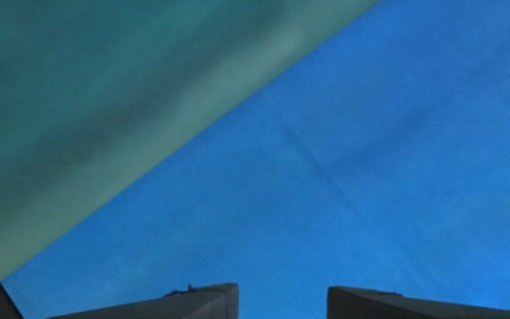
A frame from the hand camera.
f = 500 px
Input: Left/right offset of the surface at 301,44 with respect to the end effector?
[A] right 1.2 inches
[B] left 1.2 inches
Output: [A] right 1.2 inches
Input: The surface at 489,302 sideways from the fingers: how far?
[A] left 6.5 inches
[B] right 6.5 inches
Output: [B] right 6.5 inches
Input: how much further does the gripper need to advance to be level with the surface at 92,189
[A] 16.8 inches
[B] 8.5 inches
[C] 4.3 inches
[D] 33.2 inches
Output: [B] 8.5 inches
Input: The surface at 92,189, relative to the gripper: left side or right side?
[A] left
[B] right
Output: [A] left
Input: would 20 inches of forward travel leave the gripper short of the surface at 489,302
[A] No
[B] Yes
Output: [A] No
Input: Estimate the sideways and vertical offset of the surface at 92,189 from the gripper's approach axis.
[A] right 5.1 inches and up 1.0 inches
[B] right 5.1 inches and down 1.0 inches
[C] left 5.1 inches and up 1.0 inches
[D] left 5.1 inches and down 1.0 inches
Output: [D] left 5.1 inches and down 1.0 inches
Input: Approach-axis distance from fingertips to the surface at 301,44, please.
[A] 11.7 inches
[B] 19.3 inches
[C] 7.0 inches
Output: [A] 11.7 inches
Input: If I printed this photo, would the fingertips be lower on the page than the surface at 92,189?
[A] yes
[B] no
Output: [A] yes
